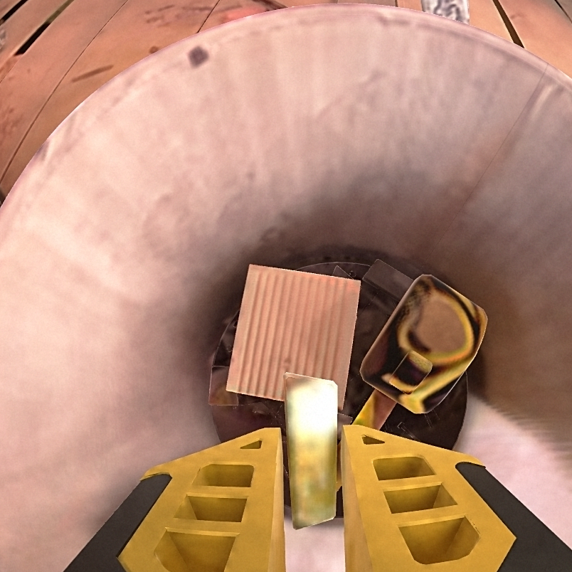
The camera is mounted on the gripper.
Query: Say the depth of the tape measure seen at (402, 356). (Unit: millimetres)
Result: ~199 millimetres.
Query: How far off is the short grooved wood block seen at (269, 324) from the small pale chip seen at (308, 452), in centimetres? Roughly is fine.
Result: ~13 centimetres.
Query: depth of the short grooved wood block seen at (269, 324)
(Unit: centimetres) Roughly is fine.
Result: ~22 centimetres.
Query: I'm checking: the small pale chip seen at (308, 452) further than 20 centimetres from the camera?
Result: No.
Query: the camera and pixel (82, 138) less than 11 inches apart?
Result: Yes.
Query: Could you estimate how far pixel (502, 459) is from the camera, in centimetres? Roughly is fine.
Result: ~18 centimetres.
